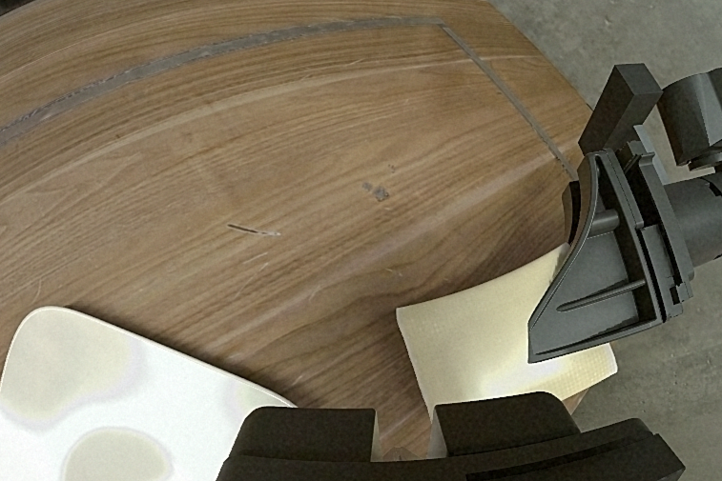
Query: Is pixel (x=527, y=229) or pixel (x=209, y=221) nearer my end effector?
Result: Pixel (x=209, y=221)
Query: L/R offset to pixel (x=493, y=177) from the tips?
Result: 0.109 meters right
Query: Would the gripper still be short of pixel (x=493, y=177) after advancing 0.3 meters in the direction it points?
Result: Nope
